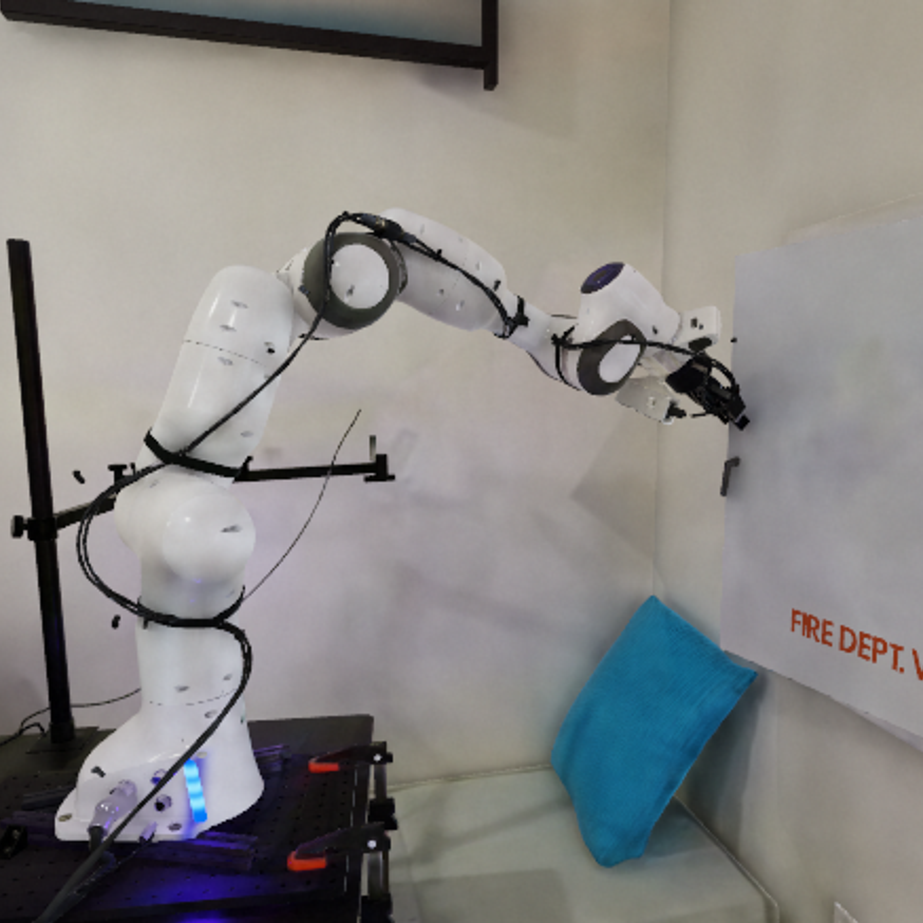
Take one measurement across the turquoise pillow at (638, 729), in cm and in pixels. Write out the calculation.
Real size ≈ 46.4 cm
Opposite edges: (578, 824), (701, 633)
Size in the image = sqrt((701 - 578)^2 + (824 - 633)^2) = 227 px
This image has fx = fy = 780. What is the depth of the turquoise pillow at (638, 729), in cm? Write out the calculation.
Depth = focal length * real size / size in the image = 780 * 46.4 / 227 = 159.4 cm
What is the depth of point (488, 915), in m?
1.356
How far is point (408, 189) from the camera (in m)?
1.630
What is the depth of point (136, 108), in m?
1.481
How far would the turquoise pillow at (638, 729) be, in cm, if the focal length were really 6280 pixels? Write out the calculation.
Depth = focal length * real size / size in the image = 6280 * 46.4 / 227 = 1283.7 cm
